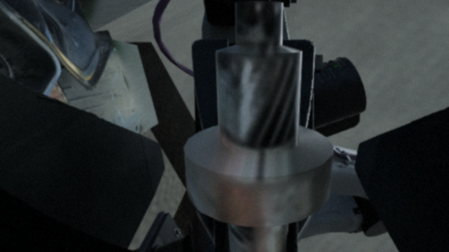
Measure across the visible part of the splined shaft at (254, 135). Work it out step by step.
Actual size ≈ 4.6 cm
Endpoints: (193, 135), (323, 135)
Size in the image = 323 - 193 = 130 px
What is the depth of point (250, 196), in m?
0.07
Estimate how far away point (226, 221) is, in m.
0.08
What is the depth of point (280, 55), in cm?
7.6
